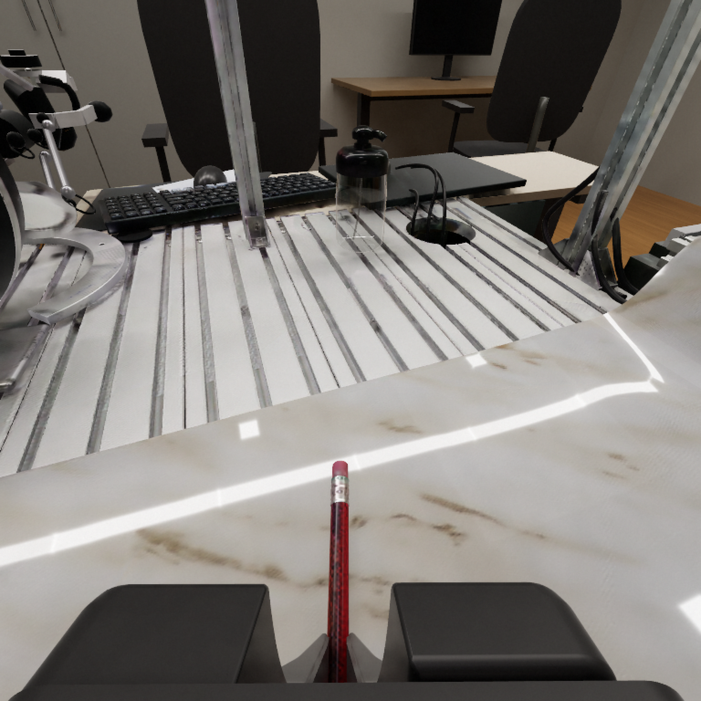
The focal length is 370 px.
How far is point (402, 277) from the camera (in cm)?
45.0
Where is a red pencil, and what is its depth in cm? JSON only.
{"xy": [341, 609], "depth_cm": 12.9}
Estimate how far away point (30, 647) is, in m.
0.17
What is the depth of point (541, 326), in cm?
39.0
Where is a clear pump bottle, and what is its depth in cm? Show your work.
Pixel: (356, 194)
Edges: (360, 252), (361, 178)
Span in pixels = sqrt((361 - 360)**2 + (252 - 178)**2) = 74 px
Actual span ~ 9.0 cm
Depth = focal length * actual span / span in pixels = 370 * 9.0 / 74 = 45.0 cm
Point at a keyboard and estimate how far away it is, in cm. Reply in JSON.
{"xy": [182, 207], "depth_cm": 55.2}
